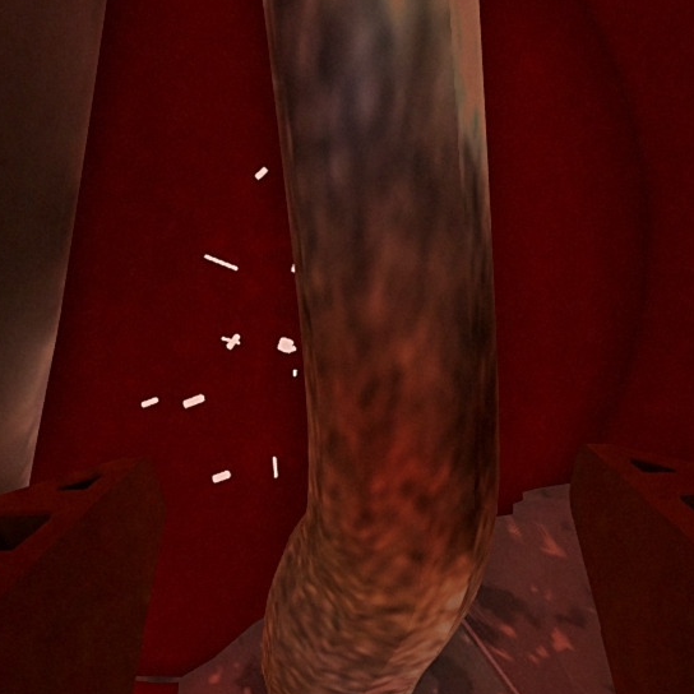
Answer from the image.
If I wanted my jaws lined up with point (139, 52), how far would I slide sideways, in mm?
42 mm to the left
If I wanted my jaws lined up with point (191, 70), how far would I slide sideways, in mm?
33 mm to the left
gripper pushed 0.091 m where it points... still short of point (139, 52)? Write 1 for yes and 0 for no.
0
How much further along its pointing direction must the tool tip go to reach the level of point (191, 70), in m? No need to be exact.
Approx. 0.05 m
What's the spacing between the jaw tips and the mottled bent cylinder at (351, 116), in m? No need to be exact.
Approx. 0.06 m
